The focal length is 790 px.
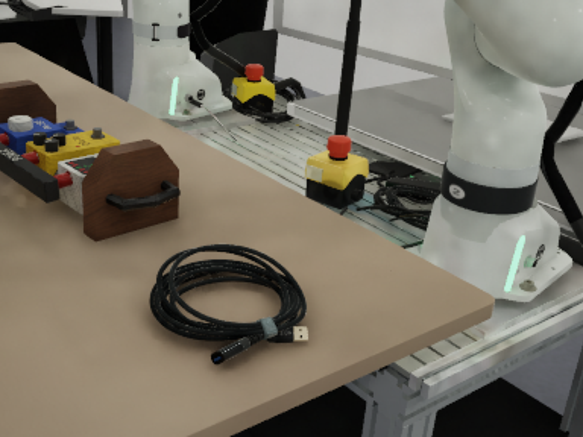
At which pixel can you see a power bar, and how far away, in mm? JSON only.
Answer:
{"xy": [22, 170], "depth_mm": 830}

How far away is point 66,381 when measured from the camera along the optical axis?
0.587 meters

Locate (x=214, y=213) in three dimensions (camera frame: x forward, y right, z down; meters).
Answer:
(0.886, -0.087, -0.006)

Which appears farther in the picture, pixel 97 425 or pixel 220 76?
pixel 220 76

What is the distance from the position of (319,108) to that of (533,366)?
1.098 metres

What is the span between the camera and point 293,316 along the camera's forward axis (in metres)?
0.680

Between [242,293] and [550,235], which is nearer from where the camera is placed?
[242,293]

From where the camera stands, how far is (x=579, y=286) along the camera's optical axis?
1.088m

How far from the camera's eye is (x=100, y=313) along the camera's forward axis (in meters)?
0.677

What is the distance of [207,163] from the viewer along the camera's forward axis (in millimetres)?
1029

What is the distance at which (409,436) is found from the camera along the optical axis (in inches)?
37.36

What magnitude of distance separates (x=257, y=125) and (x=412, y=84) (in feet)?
1.371

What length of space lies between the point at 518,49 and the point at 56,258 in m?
0.521

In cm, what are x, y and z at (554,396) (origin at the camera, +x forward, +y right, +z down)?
(212.1, 70.2, 47.6)

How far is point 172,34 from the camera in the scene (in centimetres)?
152.3

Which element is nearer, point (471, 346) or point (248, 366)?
point (248, 366)

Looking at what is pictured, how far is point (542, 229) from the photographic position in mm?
1032

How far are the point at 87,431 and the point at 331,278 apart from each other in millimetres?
304
